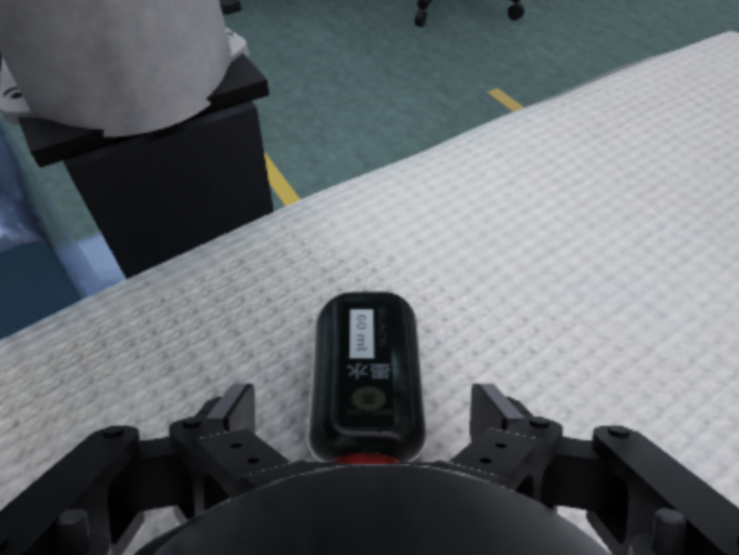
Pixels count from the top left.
**Question:** Which is nearer to us in this shot, the black bottle located at (377, 404) or point (625, 514)?
**Answer:** Of point (625, 514) and the black bottle located at (377, 404), the one nearer the lens is point (625, 514).

**Question:** Is point (197, 483) nearer to the camera than point (264, 295), or the other way round?
**Answer:** The nearer to the camera, of point (264, 295) and point (197, 483), is point (197, 483).

**Question:** What is the depth value of point (186, 108)? Round it.
**Answer:** From the lens, point (186, 108) is about 15 inches away.

**Question:** Is point (572, 117) set back farther from the camera than point (565, 255)? (yes/no)
**Answer:** yes

**Question:** depth from camera for point (181, 297)
Round it.
**Answer:** The camera sees point (181, 297) at a depth of 11 inches.

**Question:** How much is the distance from point (186, 108) to the black bottle located at (377, 404)? Round it.
**Answer:** The segment joining point (186, 108) and the black bottle located at (377, 404) has a length of 11 inches.

